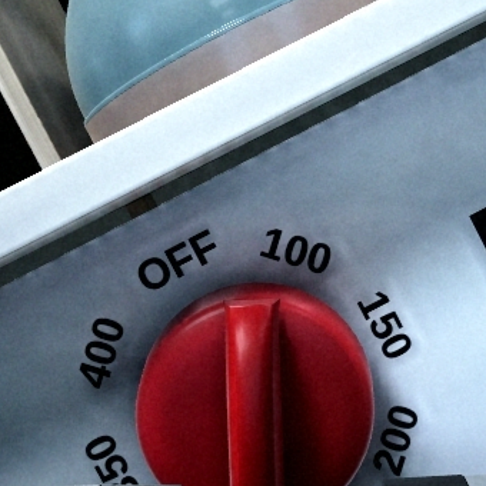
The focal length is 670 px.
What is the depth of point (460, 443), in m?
0.12
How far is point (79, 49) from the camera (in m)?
0.21
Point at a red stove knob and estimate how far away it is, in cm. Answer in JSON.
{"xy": [283, 350], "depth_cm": 10.4}
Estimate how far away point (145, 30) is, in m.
0.19
